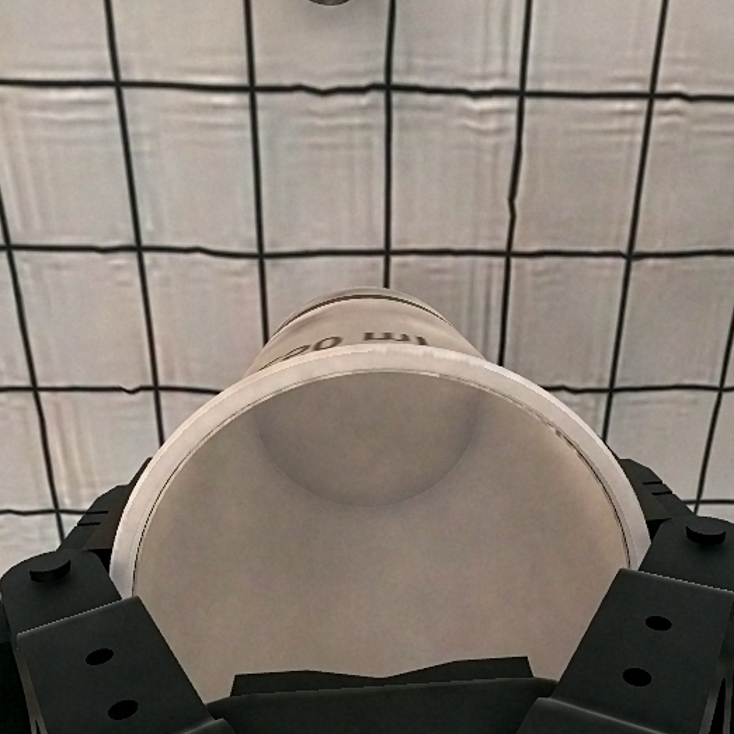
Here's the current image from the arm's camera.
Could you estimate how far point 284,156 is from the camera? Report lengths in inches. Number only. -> 8.9
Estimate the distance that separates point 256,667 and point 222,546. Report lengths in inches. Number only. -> 0.9
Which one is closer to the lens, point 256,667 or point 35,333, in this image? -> point 256,667
